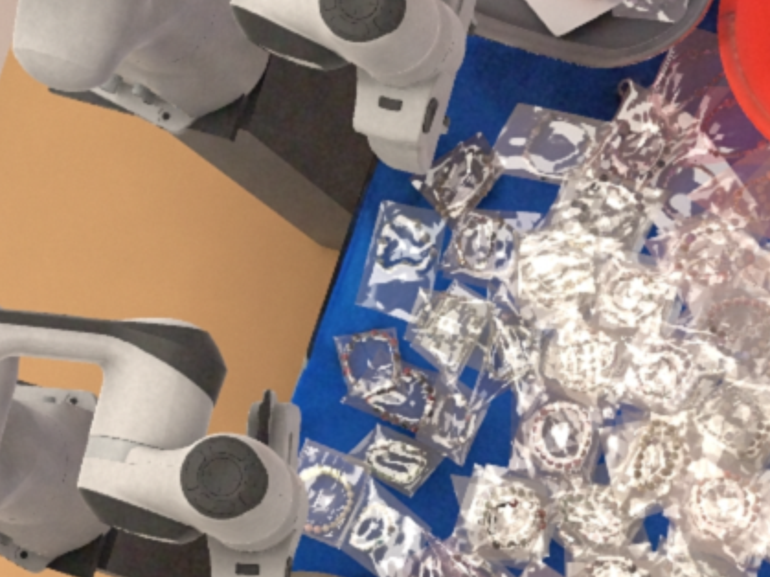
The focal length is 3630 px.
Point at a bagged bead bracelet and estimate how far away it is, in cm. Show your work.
Pixel: (701, 260)
Edges: (709, 284), (712, 220)
Apparent size = sqrt((712 - 709)^2 + (284 - 220)^2) = 64 px
Actual size: about 6.3 cm
Distance from the camera = focal length * actual size / apparent size = 3630 * 6.3 / 64 = 357.3 cm
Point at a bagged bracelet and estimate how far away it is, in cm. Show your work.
Pixel: (594, 366)
Edges: (549, 340), (619, 367)
Apparent size = sqrt((619 - 549)^2 + (367 - 340)^2) = 75 px
Actual size: about 7.4 cm
Distance from the camera = focal length * actual size / apparent size = 3630 * 7.4 / 75 = 358.2 cm
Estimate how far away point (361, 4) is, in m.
2.997
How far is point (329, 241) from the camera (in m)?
4.316
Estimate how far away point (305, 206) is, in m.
4.065
